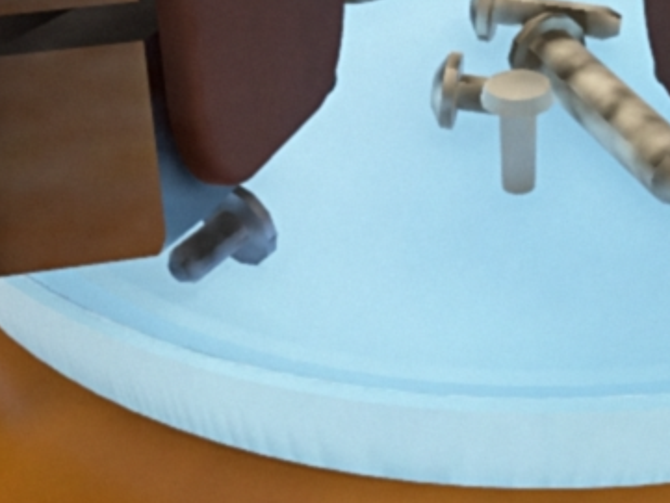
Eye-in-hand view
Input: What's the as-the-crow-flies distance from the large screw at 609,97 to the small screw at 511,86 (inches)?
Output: 0.5 in.
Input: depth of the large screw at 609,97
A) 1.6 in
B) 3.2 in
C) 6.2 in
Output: C
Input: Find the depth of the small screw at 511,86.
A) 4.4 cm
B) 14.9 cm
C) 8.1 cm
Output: B
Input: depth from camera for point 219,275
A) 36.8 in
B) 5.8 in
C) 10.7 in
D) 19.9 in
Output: B
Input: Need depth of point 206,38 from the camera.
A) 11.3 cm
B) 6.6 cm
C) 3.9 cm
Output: A
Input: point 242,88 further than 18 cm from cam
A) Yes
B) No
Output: B
